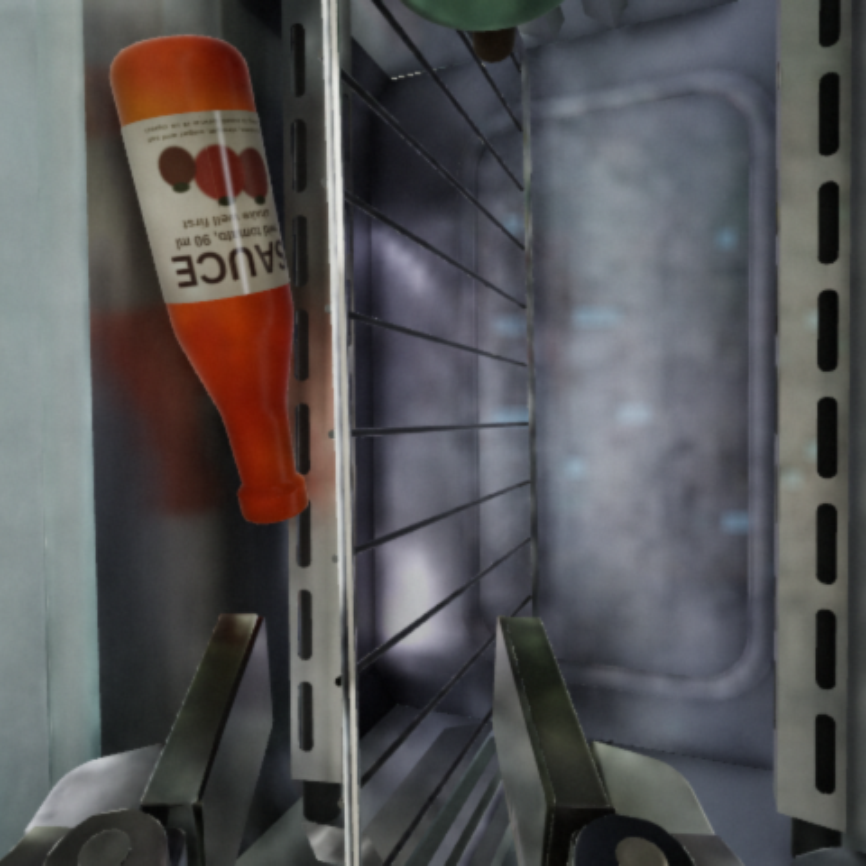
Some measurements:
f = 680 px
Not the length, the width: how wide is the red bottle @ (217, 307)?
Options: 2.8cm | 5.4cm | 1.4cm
2.8cm
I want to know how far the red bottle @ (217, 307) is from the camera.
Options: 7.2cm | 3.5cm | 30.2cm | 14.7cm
14.7cm
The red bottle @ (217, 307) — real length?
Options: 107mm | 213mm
107mm
